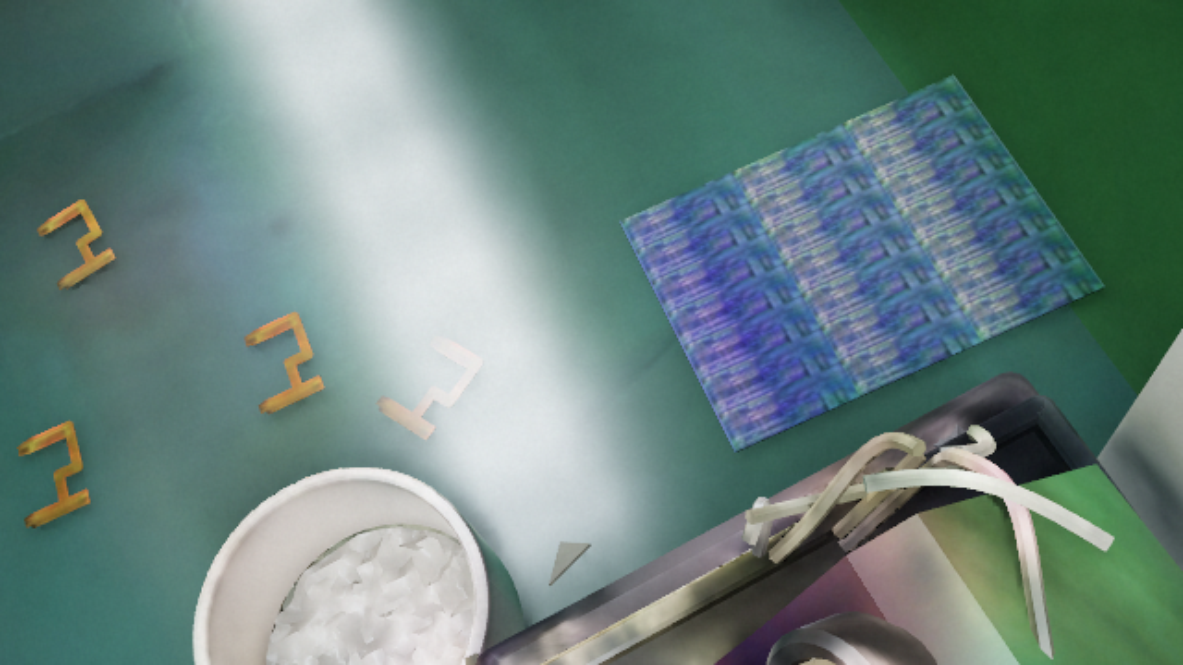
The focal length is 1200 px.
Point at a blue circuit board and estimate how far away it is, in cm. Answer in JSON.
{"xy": [858, 244], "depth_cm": 41.3}
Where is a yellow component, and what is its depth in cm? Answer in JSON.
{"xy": [69, 431], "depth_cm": 43.1}
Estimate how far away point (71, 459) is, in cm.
42.6
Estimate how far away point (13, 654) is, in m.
0.40
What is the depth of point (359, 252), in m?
0.45
